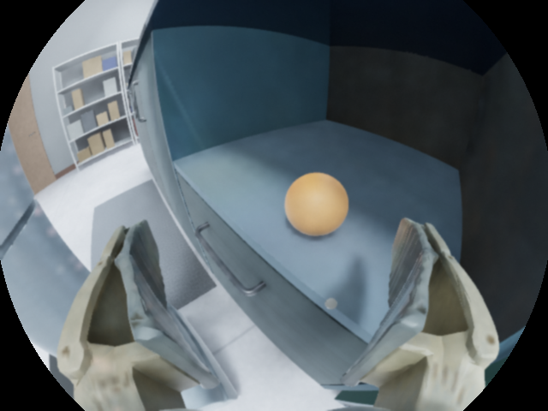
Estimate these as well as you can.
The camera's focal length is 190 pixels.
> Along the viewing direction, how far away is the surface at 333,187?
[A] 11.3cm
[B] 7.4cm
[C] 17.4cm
[C]
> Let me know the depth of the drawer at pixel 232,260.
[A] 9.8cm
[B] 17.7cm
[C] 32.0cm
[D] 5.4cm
[C]
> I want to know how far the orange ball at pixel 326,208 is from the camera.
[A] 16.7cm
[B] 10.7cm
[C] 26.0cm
[A]
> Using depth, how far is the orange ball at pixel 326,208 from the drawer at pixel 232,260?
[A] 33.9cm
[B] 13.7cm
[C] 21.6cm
[C]
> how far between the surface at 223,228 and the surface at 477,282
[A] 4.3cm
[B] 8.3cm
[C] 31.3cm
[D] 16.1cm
[C]
